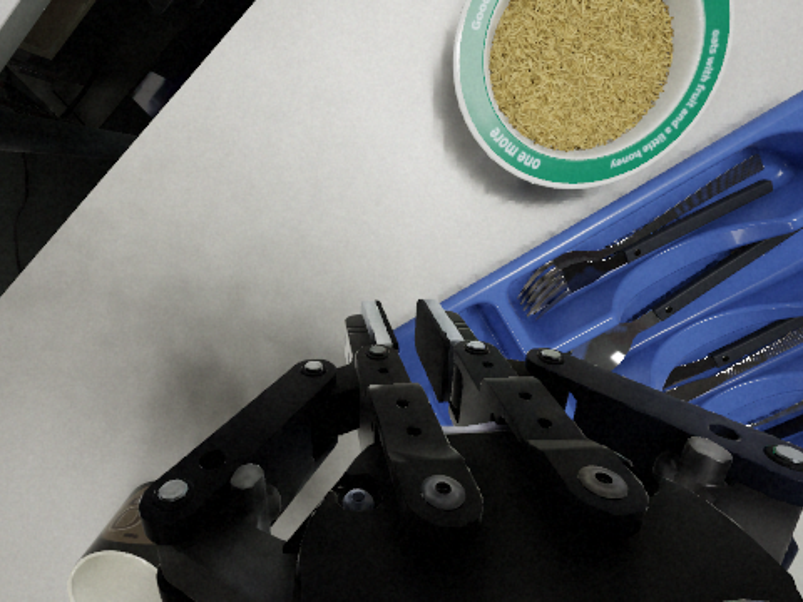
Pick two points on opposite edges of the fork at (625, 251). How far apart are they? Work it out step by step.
Actual size ≈ 17.7 cm
Opposite edges: (533, 302), (751, 183)
Apparent size = √((751 - 533)² + (302 - 183)²) = 248 px
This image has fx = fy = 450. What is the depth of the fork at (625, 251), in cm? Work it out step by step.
Distance = focal length × actual size / apparent size = 450 × 17.7 / 248 = 32.1 cm
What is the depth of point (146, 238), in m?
0.376
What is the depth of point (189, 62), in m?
0.970
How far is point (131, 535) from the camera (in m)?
0.367
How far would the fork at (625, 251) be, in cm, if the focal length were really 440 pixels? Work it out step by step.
Distance = focal length × actual size / apparent size = 440 × 17.7 / 248 = 31.4 cm
